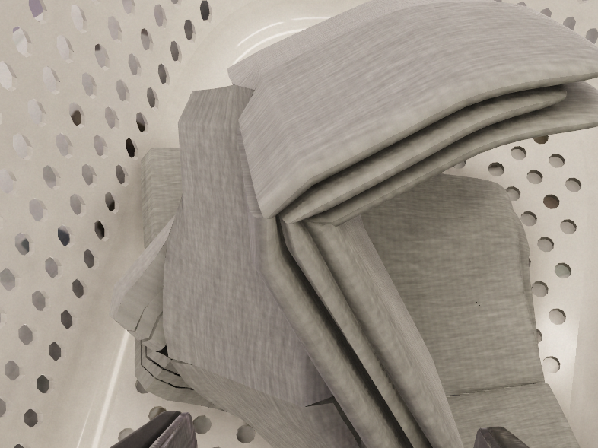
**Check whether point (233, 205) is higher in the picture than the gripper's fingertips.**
Yes.

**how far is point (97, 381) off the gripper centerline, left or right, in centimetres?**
That's 8.3 centimetres left.

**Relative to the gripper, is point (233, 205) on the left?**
yes

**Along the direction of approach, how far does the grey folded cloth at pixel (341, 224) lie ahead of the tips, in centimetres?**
Roughly 2.5 centimetres.

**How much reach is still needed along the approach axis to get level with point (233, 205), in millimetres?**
That'd be 70 millimetres.

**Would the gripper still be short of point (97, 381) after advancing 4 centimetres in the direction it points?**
yes

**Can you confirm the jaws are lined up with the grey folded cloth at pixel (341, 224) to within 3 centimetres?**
yes

